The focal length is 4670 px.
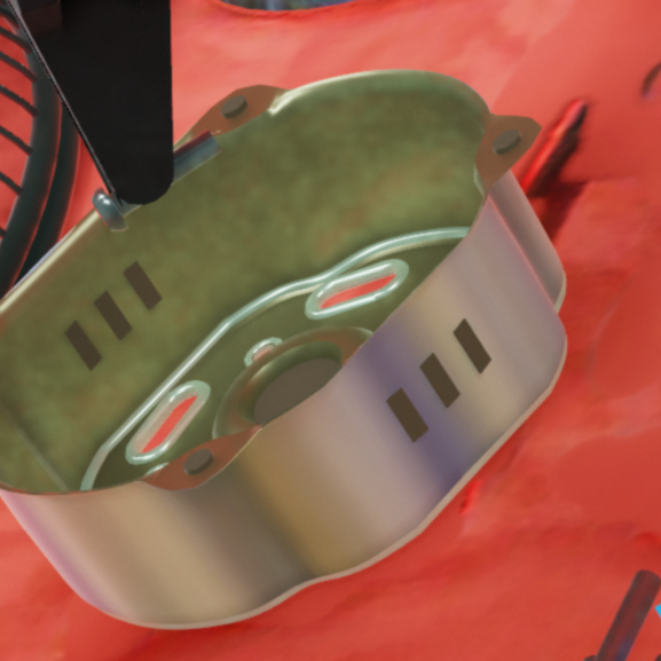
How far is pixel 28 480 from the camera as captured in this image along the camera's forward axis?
0.619 meters

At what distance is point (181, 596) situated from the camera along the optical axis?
58.9 centimetres

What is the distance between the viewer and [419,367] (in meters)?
0.579

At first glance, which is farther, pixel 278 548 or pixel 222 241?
pixel 222 241

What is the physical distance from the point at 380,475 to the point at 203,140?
0.050 meters

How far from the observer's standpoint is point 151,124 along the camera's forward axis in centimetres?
58.6

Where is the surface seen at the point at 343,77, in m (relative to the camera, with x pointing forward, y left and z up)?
(0.631, -0.002, 0.034)

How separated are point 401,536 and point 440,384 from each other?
0.78 inches

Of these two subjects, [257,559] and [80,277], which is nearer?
[257,559]

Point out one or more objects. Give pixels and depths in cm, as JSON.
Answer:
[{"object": "metal motor housing", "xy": [352, 173], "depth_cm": 64.0}]

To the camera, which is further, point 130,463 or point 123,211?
point 130,463

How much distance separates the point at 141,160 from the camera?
0.588 metres

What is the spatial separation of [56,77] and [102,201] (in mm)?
21

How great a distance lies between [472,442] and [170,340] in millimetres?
73

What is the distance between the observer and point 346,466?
576 millimetres

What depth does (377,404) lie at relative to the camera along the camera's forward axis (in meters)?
0.576

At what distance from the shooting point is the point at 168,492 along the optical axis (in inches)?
22.74

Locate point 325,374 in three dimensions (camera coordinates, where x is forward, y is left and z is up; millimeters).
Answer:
(615, 1, -6)
